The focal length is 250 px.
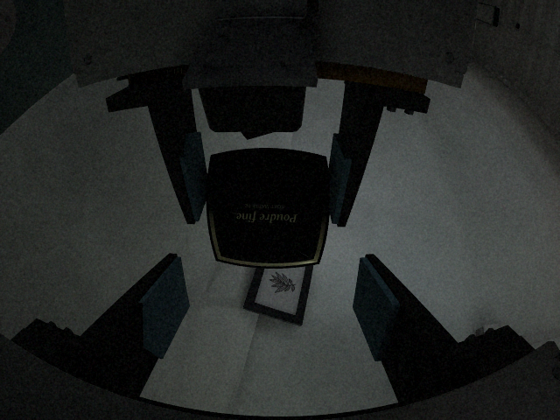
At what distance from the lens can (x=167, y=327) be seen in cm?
8.6

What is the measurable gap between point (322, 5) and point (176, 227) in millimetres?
231

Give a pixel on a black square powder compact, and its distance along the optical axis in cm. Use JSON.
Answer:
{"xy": [285, 192], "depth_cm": 12.8}

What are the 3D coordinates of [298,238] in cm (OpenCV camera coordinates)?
(1.0, 1.6, 13.4)

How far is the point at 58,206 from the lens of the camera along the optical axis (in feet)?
0.358

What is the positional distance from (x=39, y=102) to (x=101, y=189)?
7.6 centimetres

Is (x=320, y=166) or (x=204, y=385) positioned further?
(x=204, y=385)

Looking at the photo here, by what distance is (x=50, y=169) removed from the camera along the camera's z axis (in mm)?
101

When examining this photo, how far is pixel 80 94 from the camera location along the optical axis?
112mm

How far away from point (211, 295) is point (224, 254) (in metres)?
0.209

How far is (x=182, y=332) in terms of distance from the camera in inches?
9.79

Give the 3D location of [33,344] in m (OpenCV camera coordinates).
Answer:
(-0.065, 0.035, 0.035)

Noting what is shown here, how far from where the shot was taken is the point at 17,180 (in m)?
0.079

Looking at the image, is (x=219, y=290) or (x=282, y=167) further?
(x=219, y=290)

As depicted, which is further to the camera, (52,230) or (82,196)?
(82,196)

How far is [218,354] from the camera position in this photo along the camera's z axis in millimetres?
339

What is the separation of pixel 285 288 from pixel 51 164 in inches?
17.51

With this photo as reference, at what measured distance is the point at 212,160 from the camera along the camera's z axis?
0.422 feet
